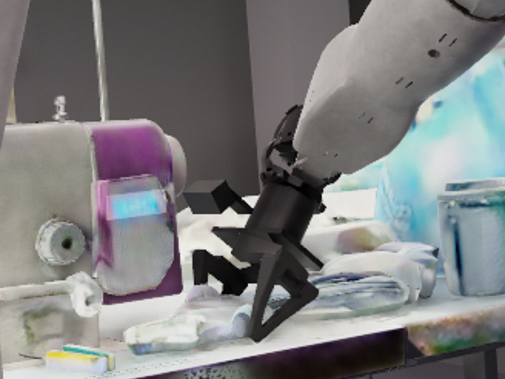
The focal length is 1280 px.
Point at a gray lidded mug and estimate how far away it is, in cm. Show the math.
Pixel: (474, 239)
Opposite edges: (491, 197), (499, 294)
Span in pixels = sqrt((499 - 491)^2 + (294 - 197)^2) = 97 px
Physical span: about 10.5 cm
Depth = focal length * physical span / span in pixels = 1280 * 10.5 / 97 = 138.6 cm
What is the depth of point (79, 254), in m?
1.192
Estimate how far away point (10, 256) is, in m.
1.184
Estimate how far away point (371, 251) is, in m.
1.428
